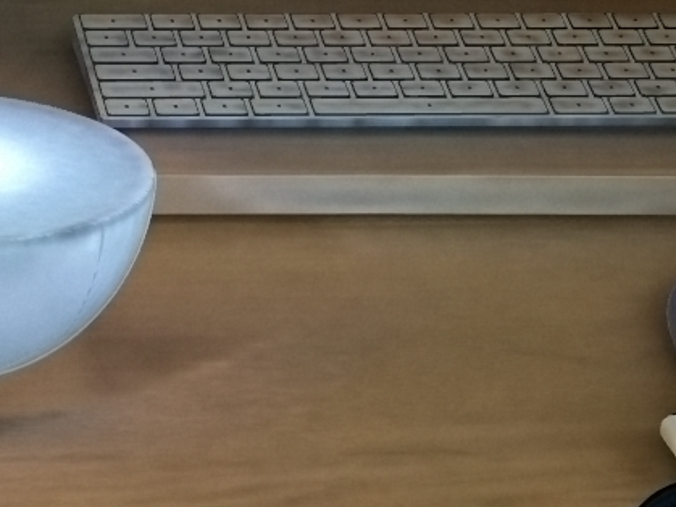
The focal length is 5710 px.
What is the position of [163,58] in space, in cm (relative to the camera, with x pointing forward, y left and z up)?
(221.4, 6.8, 7.5)

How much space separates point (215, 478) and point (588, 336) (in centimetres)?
19.3

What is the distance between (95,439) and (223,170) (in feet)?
0.719

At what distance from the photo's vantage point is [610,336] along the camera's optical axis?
2041 millimetres

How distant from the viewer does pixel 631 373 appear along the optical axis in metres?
2.009

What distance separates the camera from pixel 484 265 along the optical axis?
2.101 metres

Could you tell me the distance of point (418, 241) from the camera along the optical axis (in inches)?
83.54

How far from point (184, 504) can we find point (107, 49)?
0.375 m

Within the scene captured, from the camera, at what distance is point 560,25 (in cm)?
227.0

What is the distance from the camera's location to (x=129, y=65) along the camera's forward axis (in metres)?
2.205

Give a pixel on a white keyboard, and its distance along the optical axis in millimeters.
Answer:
[216, 54], 2221 millimeters

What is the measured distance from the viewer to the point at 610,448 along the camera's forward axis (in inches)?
76.56

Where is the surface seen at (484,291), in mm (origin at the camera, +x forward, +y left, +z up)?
(2077, -53, -14)

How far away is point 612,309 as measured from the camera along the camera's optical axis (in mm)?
2066
